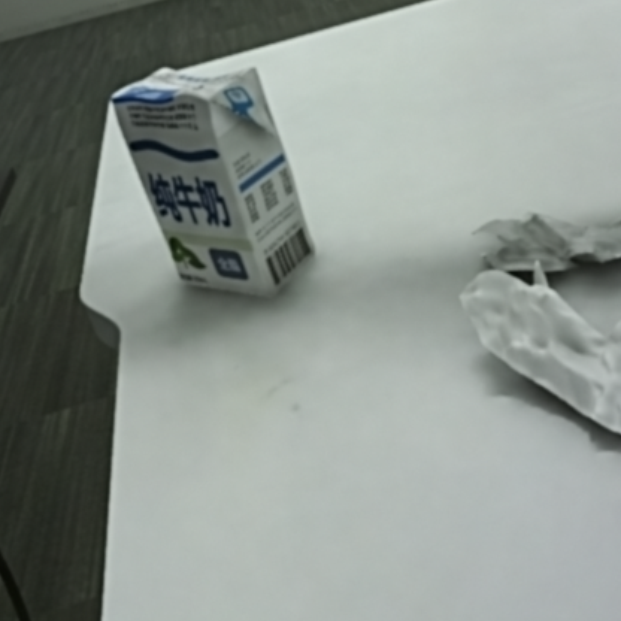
What's the distance between the point at x=287, y=282 and the white crumpled tissue at x=517, y=318? Tell me briefly.
Answer: The estimated distance from the white crumpled tissue at x=517, y=318 to the point at x=287, y=282 is 15.7cm.
Does the white crumpled tissue at x=517, y=318 lie farther from the camera than the point at x=287, y=282? (Y/N)
Answer: N.
Judging from the image, how far is the point at x=463, y=481 from the point at x=312, y=200? Tell me briefly.
Answer: A string stretched from the point at x=463, y=481 to the point at x=312, y=200 would measure 26.4cm.
Report the depth value at the point at x=463, y=481. Tell me briefly.
Answer: Along the camera's viewing axis, the point at x=463, y=481 is 33.7cm out.
Please determine how far apart the point at x=127, y=444 and the point at x=532, y=333 are. Tell me briefly.
Answer: A string stretched from the point at x=127, y=444 to the point at x=532, y=333 would measure 17.3cm.
Please report the distance between the lens and the point at x=532, y=333. Tell me briefly.
Answer: Seen from the camera, the point at x=532, y=333 lies at a depth of 35.6cm.
